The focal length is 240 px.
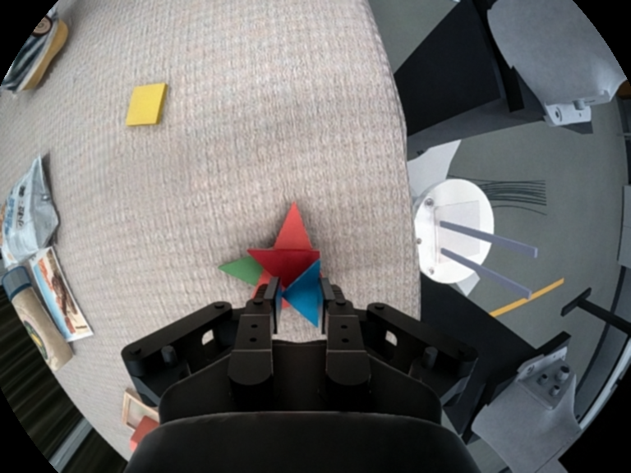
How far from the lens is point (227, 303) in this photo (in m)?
0.11

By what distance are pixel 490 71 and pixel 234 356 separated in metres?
0.31

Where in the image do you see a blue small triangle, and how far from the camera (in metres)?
(306,299), 0.157 metres

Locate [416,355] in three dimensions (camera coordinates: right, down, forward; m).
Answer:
(0.041, 0.049, 0.084)

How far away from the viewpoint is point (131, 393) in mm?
198

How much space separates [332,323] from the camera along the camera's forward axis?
87mm

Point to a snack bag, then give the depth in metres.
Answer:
(44, 234), 0.142 metres

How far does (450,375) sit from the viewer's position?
67mm

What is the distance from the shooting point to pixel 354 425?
0.02 m

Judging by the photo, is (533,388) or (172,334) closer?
(172,334)

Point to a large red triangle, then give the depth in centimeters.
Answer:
(288, 240), 16.7 centimeters

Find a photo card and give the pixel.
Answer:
[47, 259]

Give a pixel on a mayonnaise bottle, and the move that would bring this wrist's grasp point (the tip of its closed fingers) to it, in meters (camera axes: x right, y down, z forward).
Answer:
(66, 349), offset (-0.332, 0.118, 0.024)

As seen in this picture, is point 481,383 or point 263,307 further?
point 481,383

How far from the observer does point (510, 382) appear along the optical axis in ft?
0.70

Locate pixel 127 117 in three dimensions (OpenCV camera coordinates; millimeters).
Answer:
(-160, -102, 143)

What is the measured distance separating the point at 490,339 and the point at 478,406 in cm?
12.7

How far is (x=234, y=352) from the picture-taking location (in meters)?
0.06

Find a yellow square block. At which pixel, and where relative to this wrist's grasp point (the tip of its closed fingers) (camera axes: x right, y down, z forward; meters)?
(149, 95), offset (-0.127, -0.154, -0.011)

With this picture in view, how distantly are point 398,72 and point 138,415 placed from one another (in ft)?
2.39

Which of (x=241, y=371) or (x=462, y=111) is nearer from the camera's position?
(x=241, y=371)

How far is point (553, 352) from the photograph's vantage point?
215mm

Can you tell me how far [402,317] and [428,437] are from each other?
0.263ft
